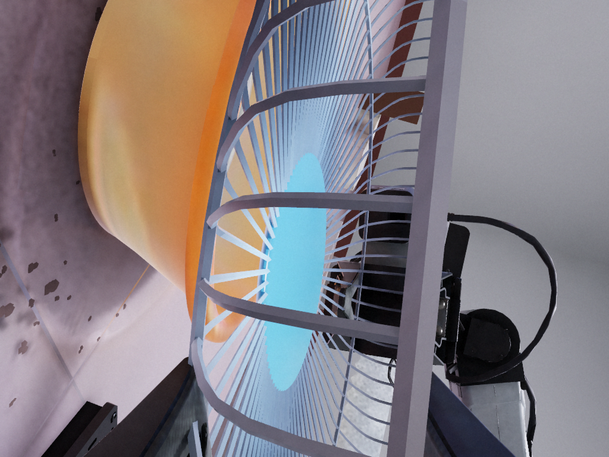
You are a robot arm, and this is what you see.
**Question:** Straight-line distance, the wire fan guard at pixel x=286, y=369 to pixel x=285, y=21? (Unit: metres) No need to be exact. Reply in plain English.
**Answer:** The Euclidean distance from the wire fan guard at pixel x=286, y=369 to pixel x=285, y=21 measures 0.17 m.

**Question:** how far away is pixel x=285, y=21 from the camera in this shot
(Unit: metres) No need to be exact. Reply in plain English.
**Answer:** Seen from the camera, pixel x=285, y=21 lies at a depth of 0.07 m.

**Question:** does pixel x=389, y=371 exceed 0.3 m in distance from the camera
**Answer:** yes

**Question:** pixel x=436, y=360 further than 0.6 m from cam
**Answer:** no

